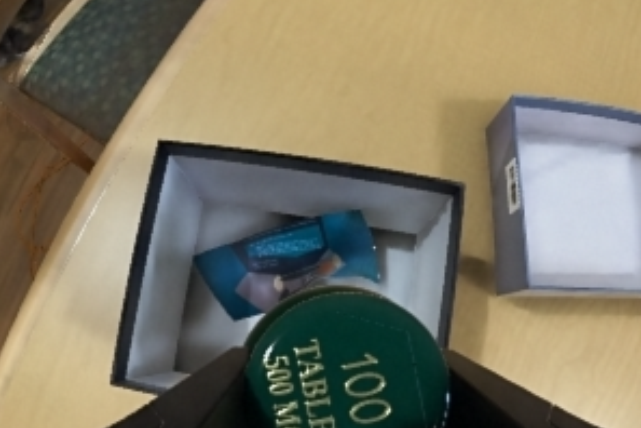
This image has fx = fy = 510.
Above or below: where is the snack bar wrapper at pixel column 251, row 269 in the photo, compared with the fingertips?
In the photo, the snack bar wrapper at pixel column 251, row 269 is above the fingertips.
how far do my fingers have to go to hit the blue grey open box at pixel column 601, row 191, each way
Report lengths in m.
I'd say 0.219 m to the right, 0.006 m up and 0.248 m forward.
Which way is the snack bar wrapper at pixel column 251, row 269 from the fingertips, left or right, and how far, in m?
Approximately 0.041 m to the left.
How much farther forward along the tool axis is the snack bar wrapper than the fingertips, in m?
Roughly 0.211 m.
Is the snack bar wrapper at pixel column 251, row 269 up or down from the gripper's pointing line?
For pointing at the snack bar wrapper at pixel column 251, row 269, the required vertical shift in the tool frame is down.
